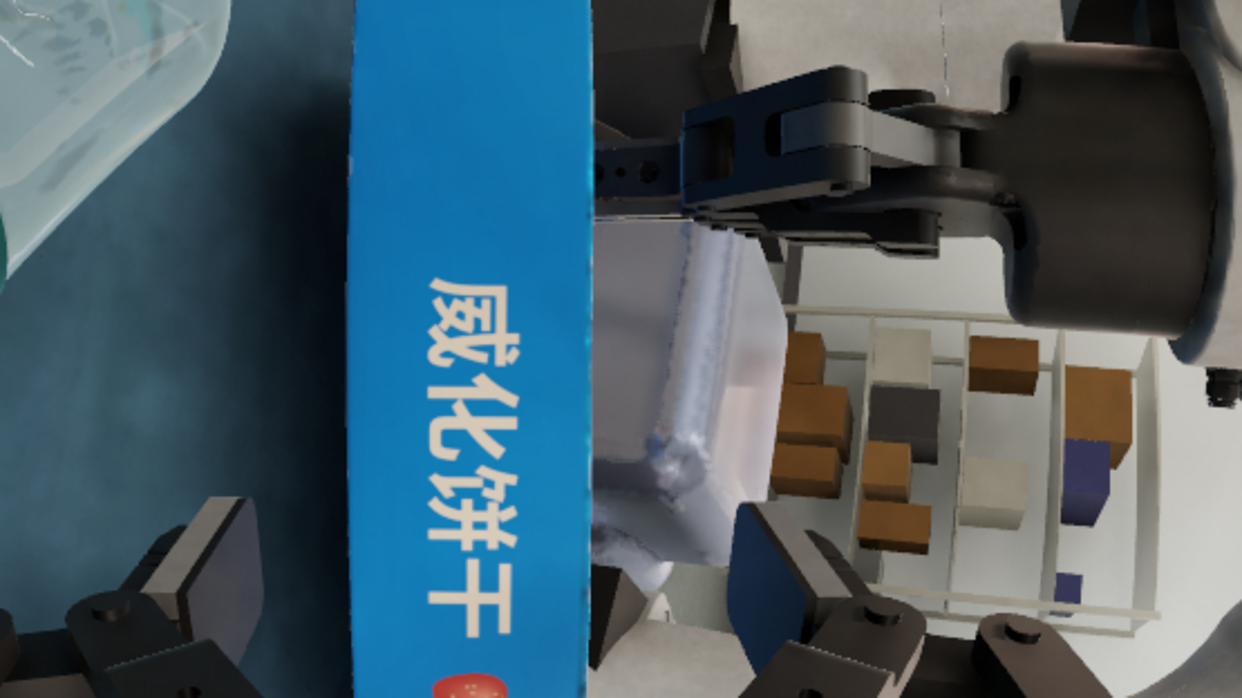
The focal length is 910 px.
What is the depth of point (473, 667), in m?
0.184
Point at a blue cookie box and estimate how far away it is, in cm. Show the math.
Position in the image: (426, 211)
Opposite edges: (346, 343), (590, 345)
Apparent span = sqrt((590 - 346)**2 + (345 - 343)**2) = 244 px
Real span ~ 4.7 cm
Depth = focal length * real span / apparent span = 910 * 4.7 / 244 = 17.5 cm
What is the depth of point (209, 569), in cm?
12.3
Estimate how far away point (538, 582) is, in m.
0.182
